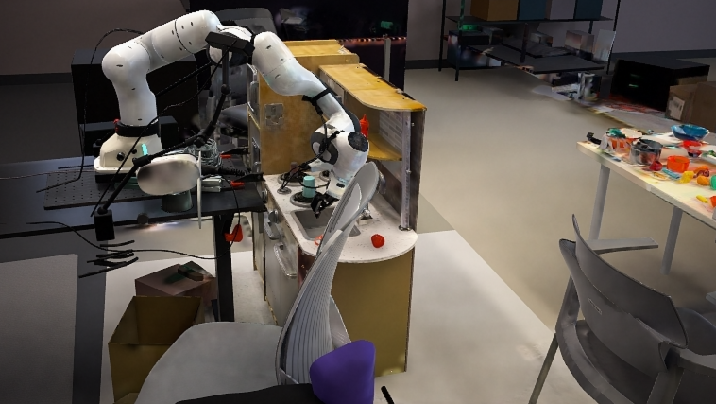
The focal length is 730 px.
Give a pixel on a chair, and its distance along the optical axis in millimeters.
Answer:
(615, 367), 1990 millimeters

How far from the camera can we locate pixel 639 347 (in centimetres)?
173.3

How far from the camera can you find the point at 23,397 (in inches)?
96.28

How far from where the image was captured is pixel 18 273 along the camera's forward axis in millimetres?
3211

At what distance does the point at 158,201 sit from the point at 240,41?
25.12 inches

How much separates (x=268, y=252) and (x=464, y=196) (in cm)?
162.3

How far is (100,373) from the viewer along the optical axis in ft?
8.477

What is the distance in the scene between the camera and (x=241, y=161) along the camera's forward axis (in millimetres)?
2583

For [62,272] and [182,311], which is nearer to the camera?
[182,311]

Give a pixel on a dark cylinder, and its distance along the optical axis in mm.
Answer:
(182, 202), 2176 mm

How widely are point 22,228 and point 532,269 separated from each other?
2212 mm

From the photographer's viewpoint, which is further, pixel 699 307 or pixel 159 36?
pixel 699 307

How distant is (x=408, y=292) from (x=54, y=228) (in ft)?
3.757

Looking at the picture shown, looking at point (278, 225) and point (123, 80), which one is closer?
point (123, 80)

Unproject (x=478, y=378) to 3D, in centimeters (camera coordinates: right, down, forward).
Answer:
(42.9, 63.0, 261.7)

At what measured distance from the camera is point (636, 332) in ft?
5.640

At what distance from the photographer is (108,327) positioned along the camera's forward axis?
2848mm

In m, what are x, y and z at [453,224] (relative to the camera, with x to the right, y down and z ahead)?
(0.499, 0.118, 3.822)

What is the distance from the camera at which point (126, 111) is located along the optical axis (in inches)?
88.47
